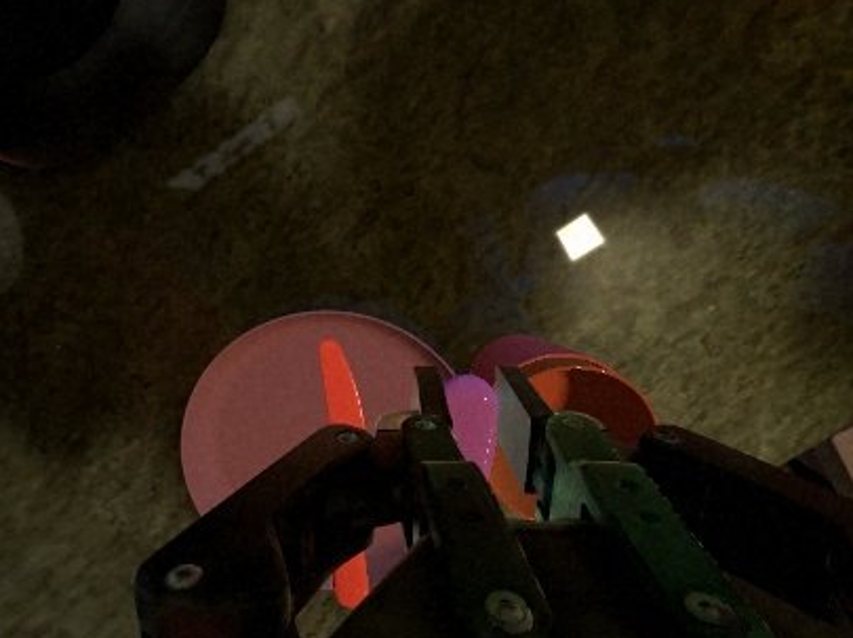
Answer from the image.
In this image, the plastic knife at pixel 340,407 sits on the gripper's left.
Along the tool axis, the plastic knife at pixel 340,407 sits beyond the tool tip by 6 inches.
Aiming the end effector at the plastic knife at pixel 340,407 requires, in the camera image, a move down.
